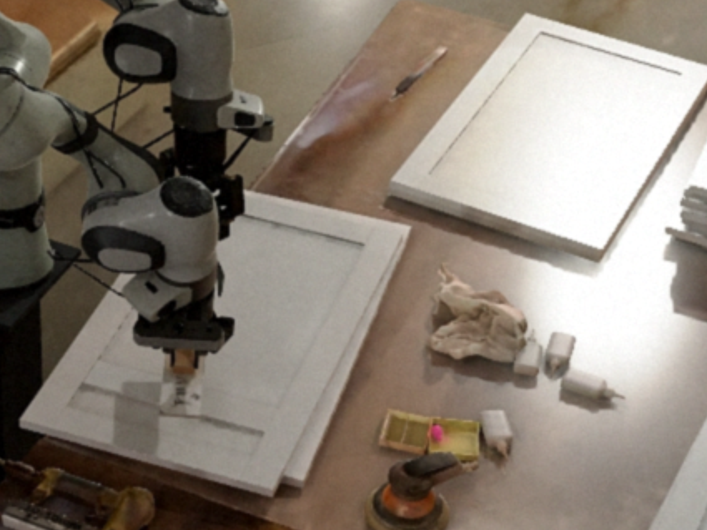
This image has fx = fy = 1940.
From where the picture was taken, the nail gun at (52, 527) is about 2.65 m away.
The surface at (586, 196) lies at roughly 3.37 m from the camera.
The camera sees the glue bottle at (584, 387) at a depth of 2.98 m.
